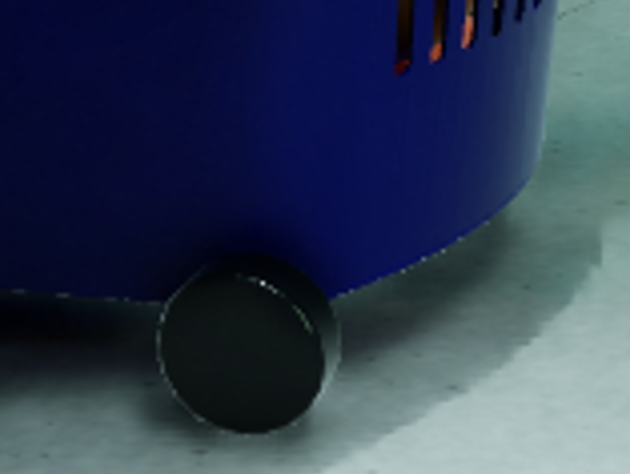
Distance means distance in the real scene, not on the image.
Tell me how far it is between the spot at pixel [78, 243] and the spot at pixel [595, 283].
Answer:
roughly 16.2 cm
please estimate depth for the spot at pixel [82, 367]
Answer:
61.6 cm, roughly.
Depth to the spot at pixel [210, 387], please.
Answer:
Maybe 56.5 cm.
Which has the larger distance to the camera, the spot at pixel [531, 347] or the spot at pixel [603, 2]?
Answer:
The spot at pixel [603, 2] is farther.
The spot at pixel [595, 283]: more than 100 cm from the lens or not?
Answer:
no
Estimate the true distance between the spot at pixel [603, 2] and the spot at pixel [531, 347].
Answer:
I'd say 36.6 cm.
